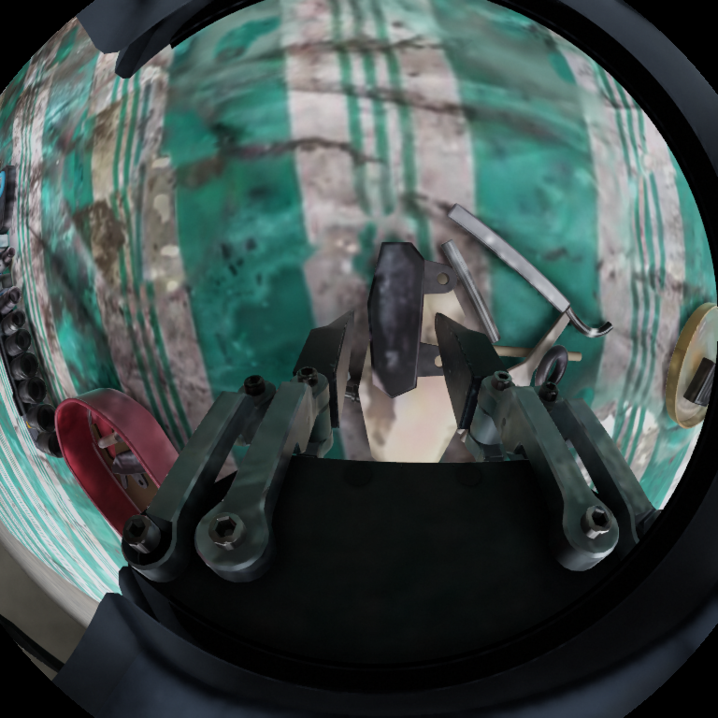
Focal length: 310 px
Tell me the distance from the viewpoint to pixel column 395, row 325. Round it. 5 inches
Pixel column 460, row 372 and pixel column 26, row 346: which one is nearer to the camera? pixel column 460, row 372
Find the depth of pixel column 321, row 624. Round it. 1 inch
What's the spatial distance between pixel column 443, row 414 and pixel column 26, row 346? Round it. 15 inches
